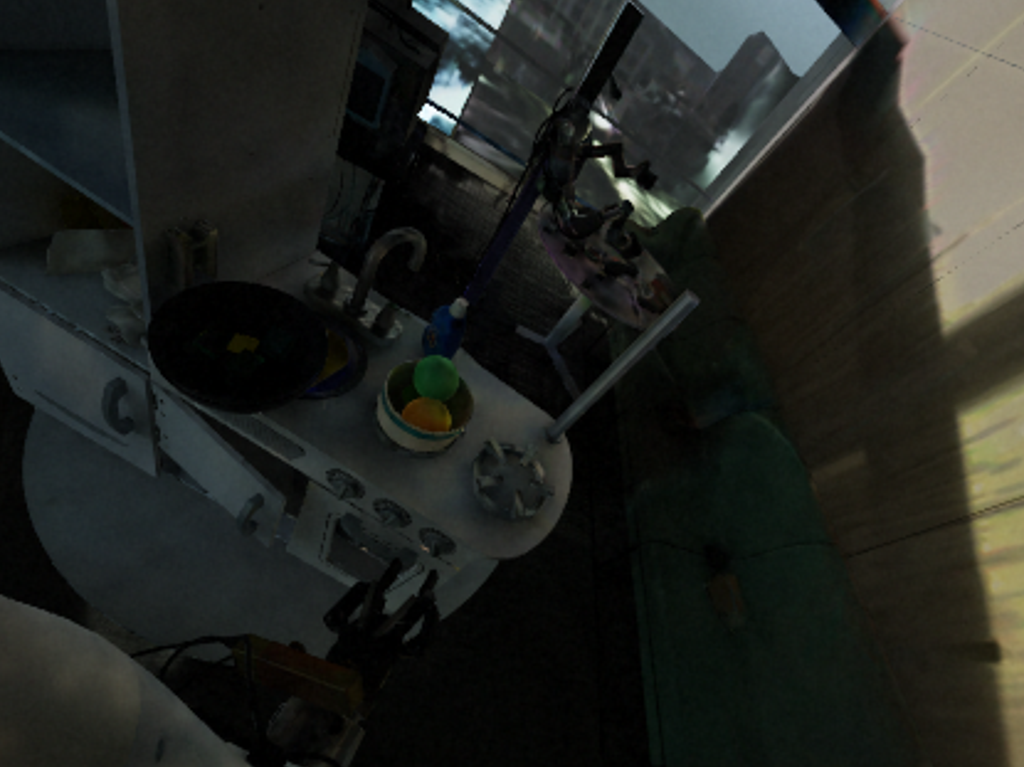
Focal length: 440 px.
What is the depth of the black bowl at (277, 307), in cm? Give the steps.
Physical size ≈ 15.3 cm
Edges: (236, 281), (236, 404)
Size in pixels = 404 − 281 = 123 px
Depth = focal length × physical size ÷ size in pixels = 440 × 15.3 ÷ 123 = 54.7 cm
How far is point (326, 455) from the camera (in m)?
0.572
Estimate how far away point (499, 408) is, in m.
0.780
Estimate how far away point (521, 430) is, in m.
0.779
